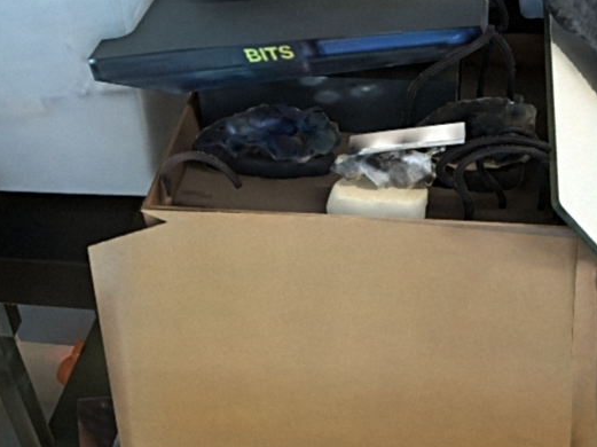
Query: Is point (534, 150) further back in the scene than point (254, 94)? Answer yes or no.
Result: No.
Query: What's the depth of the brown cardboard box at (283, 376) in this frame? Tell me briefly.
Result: Depth: 28.0 inches.
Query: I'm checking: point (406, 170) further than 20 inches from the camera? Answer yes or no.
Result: Yes.
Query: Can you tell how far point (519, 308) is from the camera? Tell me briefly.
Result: The camera is 26.3 inches from point (519, 308).
